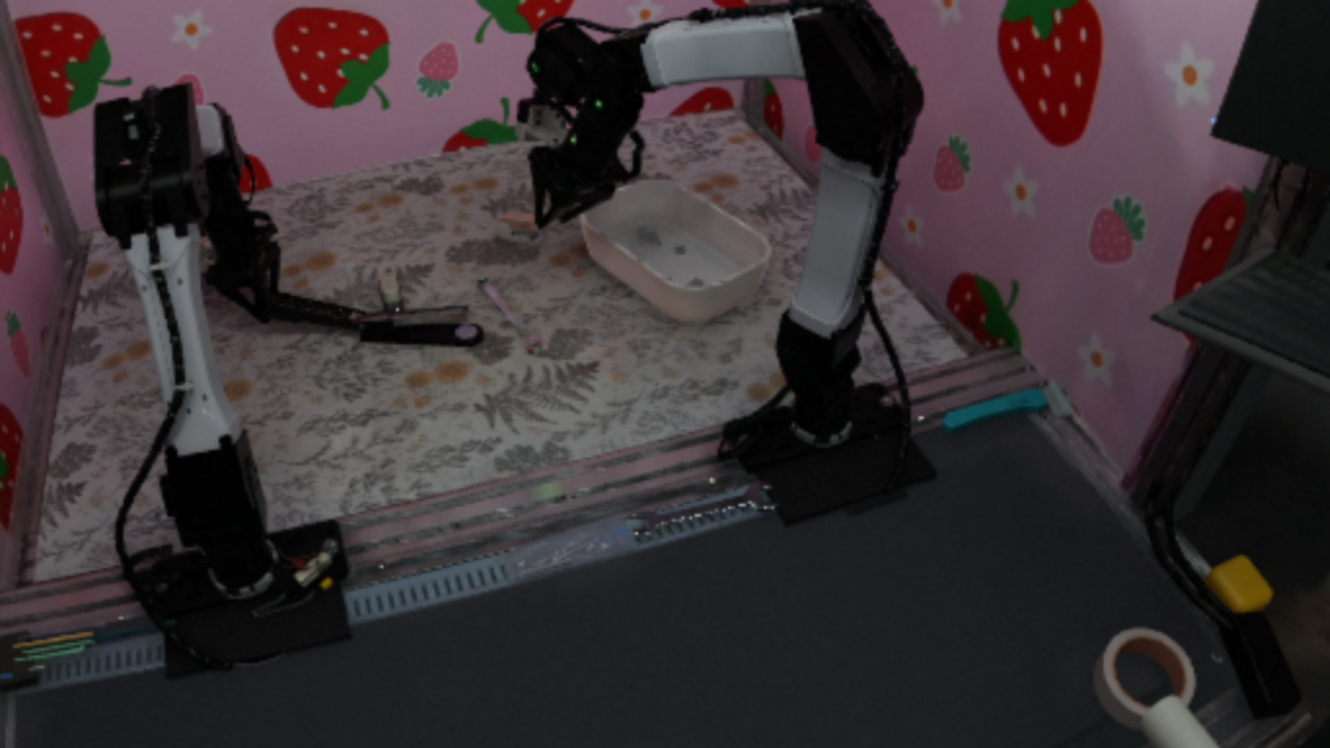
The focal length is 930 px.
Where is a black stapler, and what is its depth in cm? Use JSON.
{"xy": [369, 330], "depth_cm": 110.5}
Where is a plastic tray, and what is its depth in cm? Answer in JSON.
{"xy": [665, 212], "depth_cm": 129.4}
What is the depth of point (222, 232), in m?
1.00
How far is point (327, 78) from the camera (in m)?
1.36
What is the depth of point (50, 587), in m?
0.81
